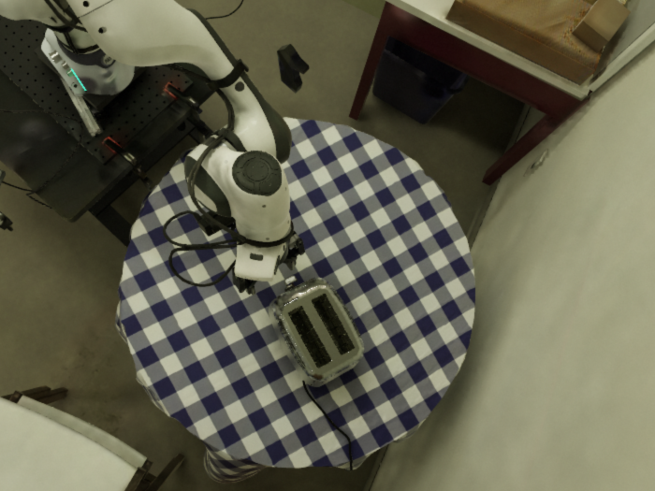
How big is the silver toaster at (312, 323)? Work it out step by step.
Real size: about 25.0 cm
Edges: (286, 277), (341, 374)
Size in the image = sqrt((341 - 286)^2 + (374 - 277)^2) = 112 px
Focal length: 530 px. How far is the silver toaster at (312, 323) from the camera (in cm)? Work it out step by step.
Distance from the camera = focal length * real size / size in the image = 530 * 25.0 / 112 = 118.3 cm
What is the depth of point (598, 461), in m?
0.827
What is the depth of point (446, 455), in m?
1.405
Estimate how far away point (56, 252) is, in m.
2.037
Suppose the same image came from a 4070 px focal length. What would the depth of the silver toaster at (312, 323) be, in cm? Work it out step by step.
Distance from the camera = focal length * real size / size in the image = 4070 * 25.0 / 112 = 908.5 cm
